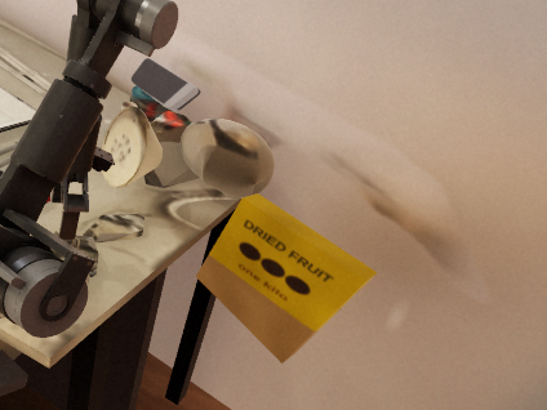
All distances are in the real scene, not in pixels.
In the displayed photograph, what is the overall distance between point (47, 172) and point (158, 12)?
0.696ft

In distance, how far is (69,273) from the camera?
574 mm

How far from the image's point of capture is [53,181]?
2.207ft

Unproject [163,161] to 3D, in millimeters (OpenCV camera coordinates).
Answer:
(-235, -90, 1245)

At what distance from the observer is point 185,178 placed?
126.9 centimetres

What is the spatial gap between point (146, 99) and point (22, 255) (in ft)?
2.672

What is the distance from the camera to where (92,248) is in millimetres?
964

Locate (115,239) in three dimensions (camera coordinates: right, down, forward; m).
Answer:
(-0.289, 0.063, 1.063)

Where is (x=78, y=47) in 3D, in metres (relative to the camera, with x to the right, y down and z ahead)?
(-0.230, -0.185, 0.703)

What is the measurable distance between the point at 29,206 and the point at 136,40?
223 millimetres

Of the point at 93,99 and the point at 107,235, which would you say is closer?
the point at 93,99

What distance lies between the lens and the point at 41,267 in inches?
22.47

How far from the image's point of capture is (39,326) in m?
0.573

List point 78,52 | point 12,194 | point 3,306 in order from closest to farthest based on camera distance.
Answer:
point 3,306
point 12,194
point 78,52

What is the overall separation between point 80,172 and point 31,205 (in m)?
0.121

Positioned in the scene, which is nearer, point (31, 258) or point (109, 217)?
point (31, 258)

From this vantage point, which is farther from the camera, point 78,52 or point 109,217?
point 109,217

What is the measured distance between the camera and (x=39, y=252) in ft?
1.954

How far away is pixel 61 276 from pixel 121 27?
29.4cm

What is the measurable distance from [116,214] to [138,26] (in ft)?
1.624

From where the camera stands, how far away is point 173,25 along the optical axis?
2.275 ft

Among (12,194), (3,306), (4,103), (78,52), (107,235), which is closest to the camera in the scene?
(3,306)

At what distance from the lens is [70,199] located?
78.2 cm
